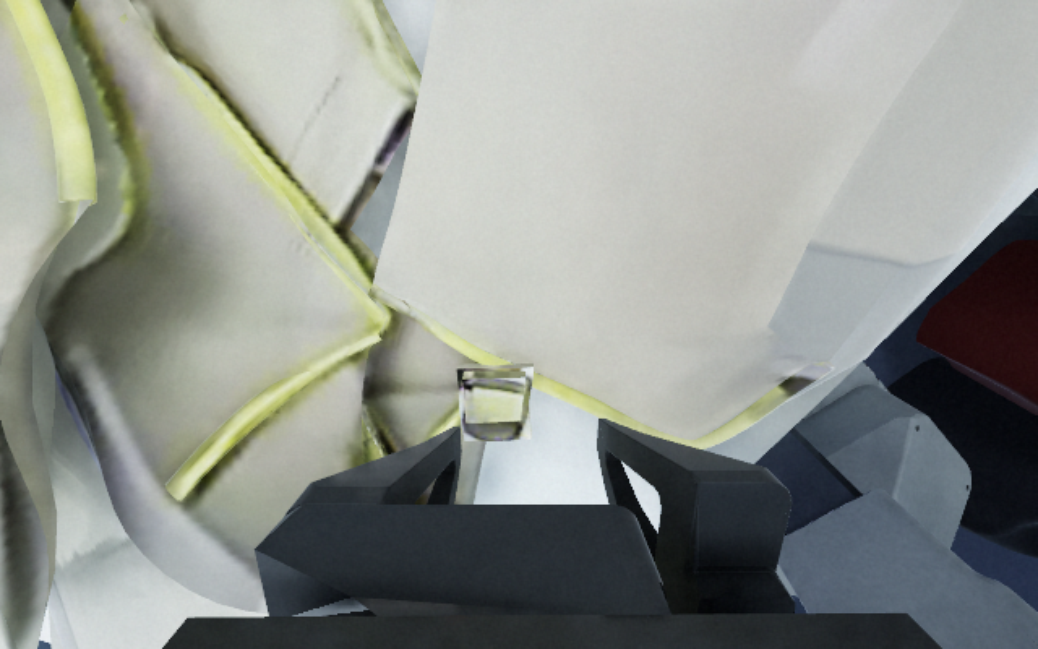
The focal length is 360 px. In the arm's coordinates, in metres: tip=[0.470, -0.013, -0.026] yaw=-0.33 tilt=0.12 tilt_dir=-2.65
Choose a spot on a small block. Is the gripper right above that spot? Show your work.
Small block: pixel (493, 396)
Where the gripper would land: (535, 367)
Gap right in the image ≈ -0.023 m
Gap up in the image ≈ -0.014 m
Image right, in the arm's axes = (cos(yaw), sin(yaw)) = (cos(-0.33), sin(-0.33)) = (0.946, -0.324)
Image up, in the arm's axes = (-sin(yaw), cos(yaw)) = (0.324, 0.946)
Move = gap right × image right + gap up × image up = -0.023 × (0.946, -0.324) + (-0.014) × (0.324, 0.946) = (-0.026, -0.006) m
New position = tip + move = (0.470, -0.013) + (-0.026, -0.006) = (0.444, -0.019) m
Length of the move = √((-0.026)² + (-0.006)²) = 0.027 m
Lined up (within 0.02 m)? 0.027 ≥ 0.02, so no
